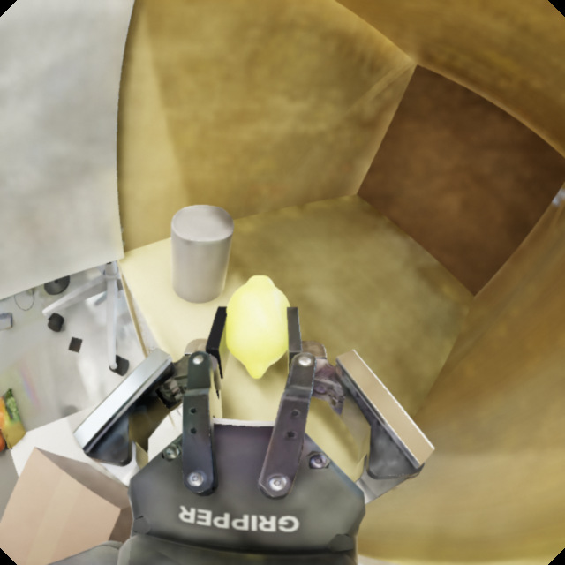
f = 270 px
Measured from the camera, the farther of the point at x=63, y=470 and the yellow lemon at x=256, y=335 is the point at x=63, y=470.
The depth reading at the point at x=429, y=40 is 140 mm.
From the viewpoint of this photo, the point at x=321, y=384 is 113 mm away.
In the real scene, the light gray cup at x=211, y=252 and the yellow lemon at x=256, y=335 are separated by 64 mm, point to point.
